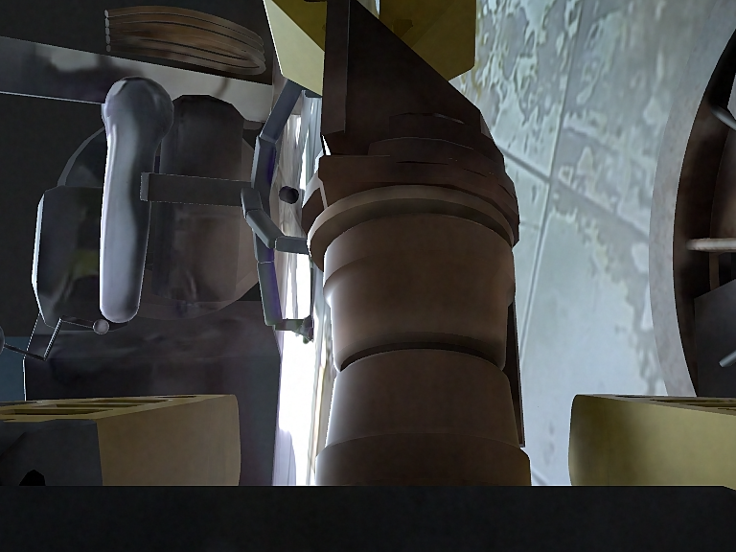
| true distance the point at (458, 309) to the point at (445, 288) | 0.004 m |
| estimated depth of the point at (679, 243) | 0.423 m |
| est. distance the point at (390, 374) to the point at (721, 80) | 0.333 m |
